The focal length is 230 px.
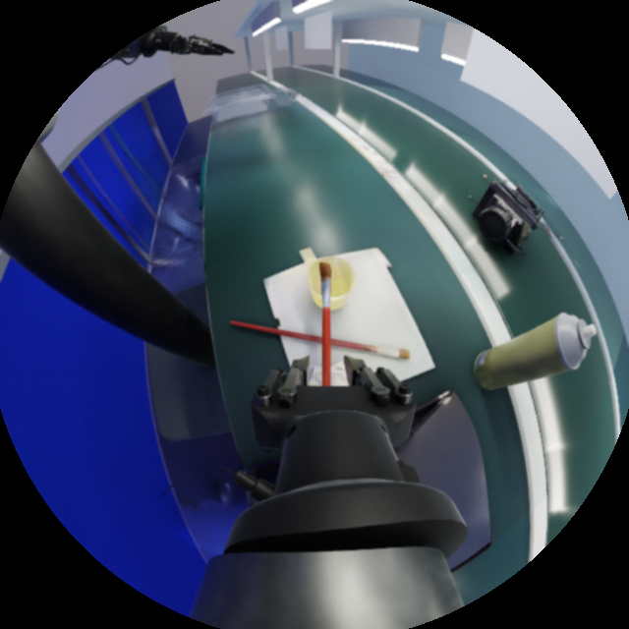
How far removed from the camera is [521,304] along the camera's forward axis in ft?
1.05

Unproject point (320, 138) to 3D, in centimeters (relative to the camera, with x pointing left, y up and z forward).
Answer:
(-1.9, 52.3, 52.8)

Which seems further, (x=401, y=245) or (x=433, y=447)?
(x=401, y=245)

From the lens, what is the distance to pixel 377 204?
404 mm

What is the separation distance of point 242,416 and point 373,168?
1.894ft

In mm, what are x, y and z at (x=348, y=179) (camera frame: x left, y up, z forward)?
(-75, 300, 437)

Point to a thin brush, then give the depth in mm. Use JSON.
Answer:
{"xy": [379, 349], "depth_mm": 284}

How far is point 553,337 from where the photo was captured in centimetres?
13.6

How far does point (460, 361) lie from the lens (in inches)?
11.23

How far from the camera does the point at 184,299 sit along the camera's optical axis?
0.78m

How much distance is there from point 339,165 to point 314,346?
1.436 ft

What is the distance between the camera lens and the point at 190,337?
0.49 metres

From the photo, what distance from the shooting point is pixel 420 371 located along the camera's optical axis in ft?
0.92

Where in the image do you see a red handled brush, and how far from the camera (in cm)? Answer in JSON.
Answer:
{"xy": [327, 349], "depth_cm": 24.5}

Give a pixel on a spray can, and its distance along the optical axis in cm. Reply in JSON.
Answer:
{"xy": [537, 355], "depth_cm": 15.8}

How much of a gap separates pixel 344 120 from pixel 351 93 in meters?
0.56

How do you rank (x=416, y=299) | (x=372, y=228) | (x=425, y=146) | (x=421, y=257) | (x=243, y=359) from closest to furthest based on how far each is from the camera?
(x=243, y=359) < (x=416, y=299) < (x=421, y=257) < (x=372, y=228) < (x=425, y=146)

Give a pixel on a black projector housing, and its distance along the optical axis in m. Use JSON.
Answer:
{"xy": [498, 223], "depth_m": 0.297}

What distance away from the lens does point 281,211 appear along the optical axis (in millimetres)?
396

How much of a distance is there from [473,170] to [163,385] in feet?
4.23

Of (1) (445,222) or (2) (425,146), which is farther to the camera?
(2) (425,146)
